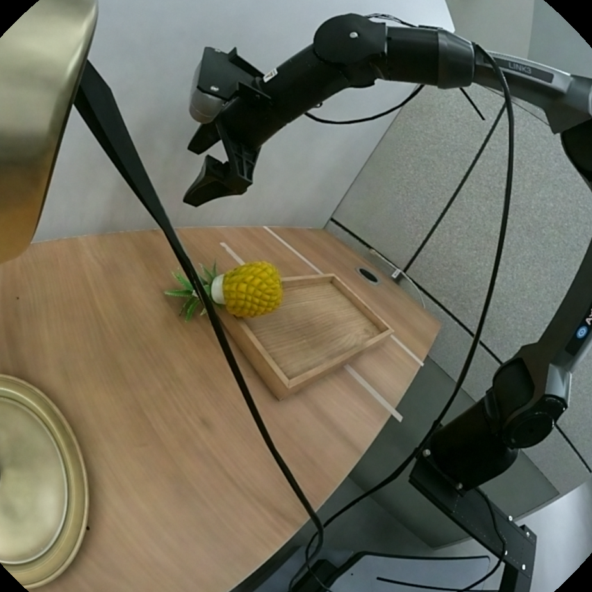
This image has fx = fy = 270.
How far are the yellow pineapple at (243,292) and the point at (403,492) from each other? Answer: About 41.0 inches, straight-line.
I'm trying to figure out if the point at (434,227) or the point at (134,122) is closer to the camera. Which? Answer: The closer one is the point at (134,122).
Which is the more faraway one, the yellow pineapple at (243,292) or the point at (575,387)? Answer: The point at (575,387) is farther.
What is the depth value of the point at (25,451)? Answer: Roughly 3.8 inches.
So how far away from us is the point at (234,466) in this picture? Answer: Roughly 7.4 inches from the viewpoint.
